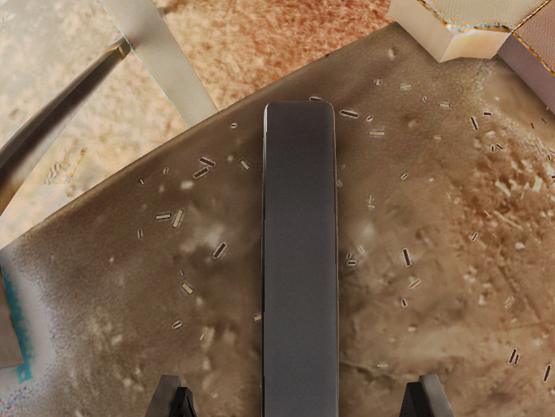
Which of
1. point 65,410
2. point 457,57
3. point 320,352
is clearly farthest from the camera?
point 457,57

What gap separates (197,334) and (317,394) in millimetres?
65

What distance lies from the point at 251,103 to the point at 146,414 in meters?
0.17

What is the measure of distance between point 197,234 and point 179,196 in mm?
21

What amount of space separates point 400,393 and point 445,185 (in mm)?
104

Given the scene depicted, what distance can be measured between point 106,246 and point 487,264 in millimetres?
190

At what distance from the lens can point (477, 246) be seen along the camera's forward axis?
19.5 cm

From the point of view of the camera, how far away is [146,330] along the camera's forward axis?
0.638 feet

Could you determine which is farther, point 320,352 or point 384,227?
point 384,227

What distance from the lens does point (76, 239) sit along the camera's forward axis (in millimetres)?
206

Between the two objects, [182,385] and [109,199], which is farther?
[109,199]

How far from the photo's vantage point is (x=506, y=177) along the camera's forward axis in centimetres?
20.2

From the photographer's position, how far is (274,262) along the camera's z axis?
0.17 m

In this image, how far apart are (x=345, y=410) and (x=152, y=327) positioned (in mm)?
98

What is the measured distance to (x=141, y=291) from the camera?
0.652 feet

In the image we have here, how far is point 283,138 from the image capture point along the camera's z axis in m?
0.18

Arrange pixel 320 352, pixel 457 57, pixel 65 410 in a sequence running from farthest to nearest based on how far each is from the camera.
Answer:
pixel 457 57
pixel 65 410
pixel 320 352

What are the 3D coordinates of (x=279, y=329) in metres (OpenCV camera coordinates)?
(0.001, 0.047, 0.164)

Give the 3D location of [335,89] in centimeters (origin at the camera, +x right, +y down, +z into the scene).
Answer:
(3.0, -6.2, 21.6)

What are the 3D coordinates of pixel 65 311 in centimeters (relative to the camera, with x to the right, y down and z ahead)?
(-10.8, 5.3, 19.8)

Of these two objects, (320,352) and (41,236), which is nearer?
(320,352)

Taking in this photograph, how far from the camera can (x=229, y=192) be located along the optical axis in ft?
0.68

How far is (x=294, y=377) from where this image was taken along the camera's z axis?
159 millimetres
